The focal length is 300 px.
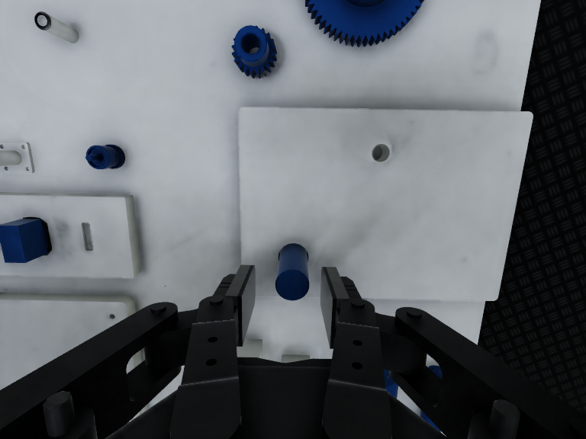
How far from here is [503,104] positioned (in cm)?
16.4

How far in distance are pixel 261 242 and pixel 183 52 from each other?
0.11 metres

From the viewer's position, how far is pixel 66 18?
15.7cm

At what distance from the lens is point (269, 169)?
16.1 centimetres

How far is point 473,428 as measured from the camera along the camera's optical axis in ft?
0.23

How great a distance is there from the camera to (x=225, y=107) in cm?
16.6

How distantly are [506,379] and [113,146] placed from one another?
0.20m

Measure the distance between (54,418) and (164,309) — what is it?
40 millimetres

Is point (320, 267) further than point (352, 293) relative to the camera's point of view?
Yes

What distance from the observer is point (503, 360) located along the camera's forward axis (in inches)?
8.23

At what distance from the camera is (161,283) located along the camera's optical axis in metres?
0.19

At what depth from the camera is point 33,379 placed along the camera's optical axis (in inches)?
2.80

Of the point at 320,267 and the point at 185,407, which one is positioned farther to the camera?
the point at 320,267

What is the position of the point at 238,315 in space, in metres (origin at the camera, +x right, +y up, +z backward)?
(-0.021, -0.038, -0.118)

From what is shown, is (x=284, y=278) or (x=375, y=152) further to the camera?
(x=375, y=152)

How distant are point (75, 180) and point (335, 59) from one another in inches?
6.43

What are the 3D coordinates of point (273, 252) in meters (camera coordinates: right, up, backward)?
(-0.011, -0.019, -0.172)
